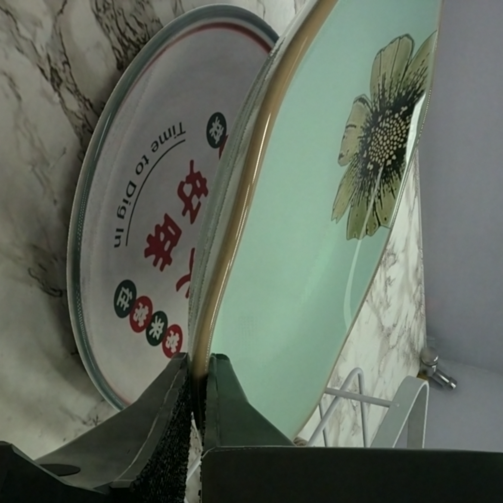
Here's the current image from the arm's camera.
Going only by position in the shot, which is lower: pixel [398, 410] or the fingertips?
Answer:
In the shot, pixel [398, 410] appears lower than the fingertips.
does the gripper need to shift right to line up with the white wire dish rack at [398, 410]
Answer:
yes
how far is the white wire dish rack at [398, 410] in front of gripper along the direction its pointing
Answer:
That'd be 5.8 centimeters.
